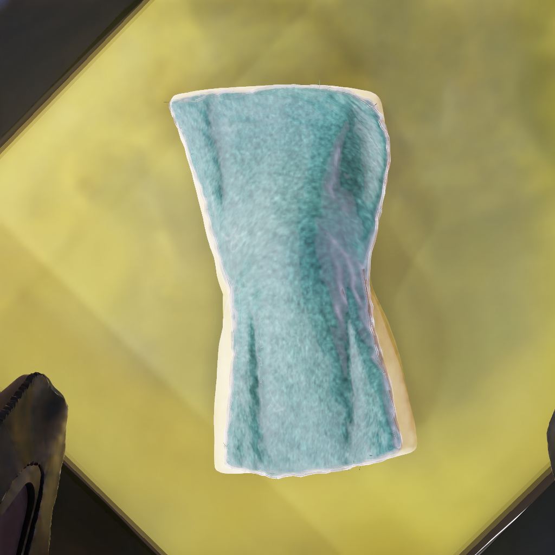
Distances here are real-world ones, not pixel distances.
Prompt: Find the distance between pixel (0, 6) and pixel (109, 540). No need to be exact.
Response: 5 inches.

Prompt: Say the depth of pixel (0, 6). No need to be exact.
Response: 5 inches.

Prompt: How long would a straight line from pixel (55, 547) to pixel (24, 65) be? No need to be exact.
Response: 5 inches.

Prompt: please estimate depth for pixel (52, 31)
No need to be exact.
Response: 6 inches.

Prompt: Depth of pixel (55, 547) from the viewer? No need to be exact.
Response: 6 inches.

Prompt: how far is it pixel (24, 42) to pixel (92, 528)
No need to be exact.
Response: 5 inches.

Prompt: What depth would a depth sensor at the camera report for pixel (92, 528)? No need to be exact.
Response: 6 inches.

